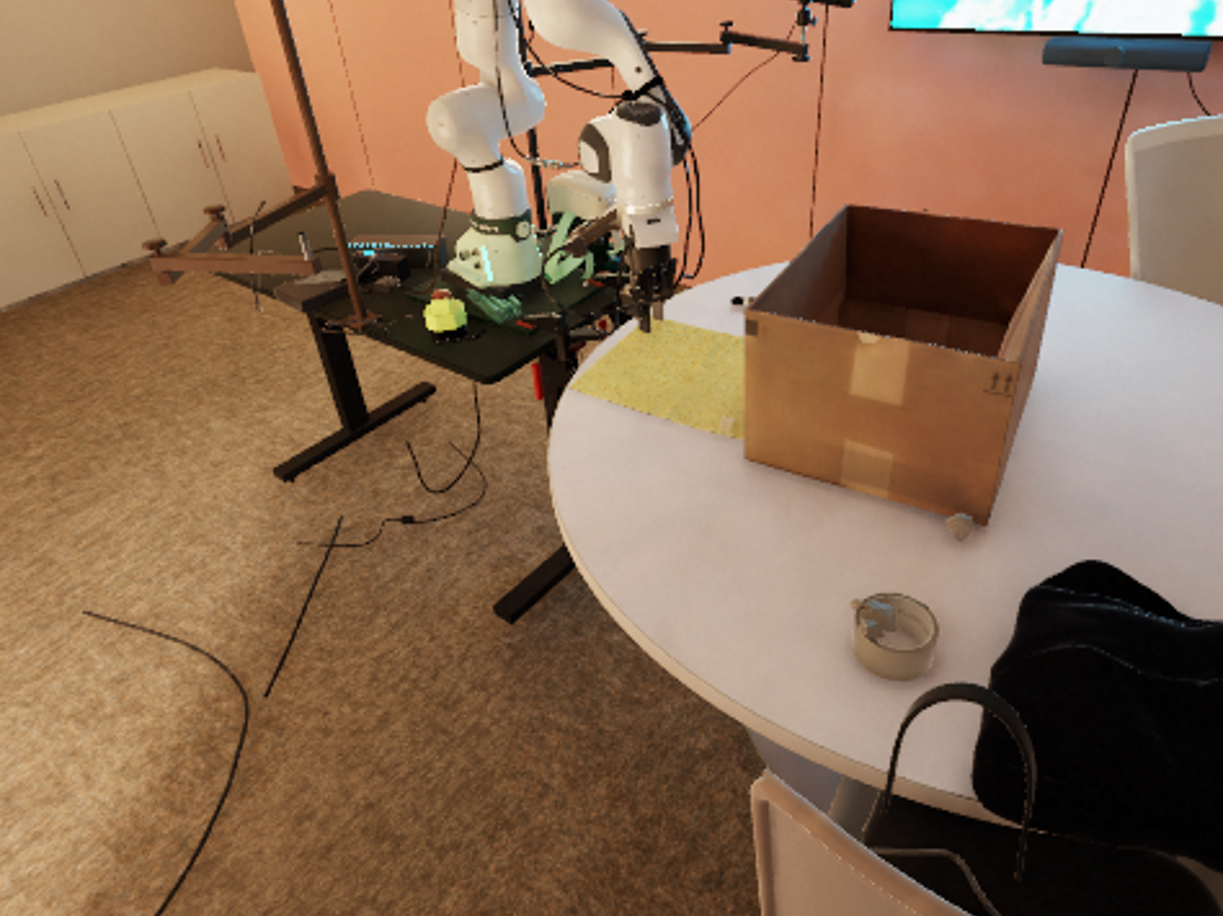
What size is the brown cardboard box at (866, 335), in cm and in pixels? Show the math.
Physical span ≈ 42.5 cm
Opposite edges: (748, 304), (1034, 380)
Span in the image = √((1034 − 748)² + (380 − 304)²) = 296 px
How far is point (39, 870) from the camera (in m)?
1.56
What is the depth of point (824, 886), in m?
0.64
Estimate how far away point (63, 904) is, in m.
1.50
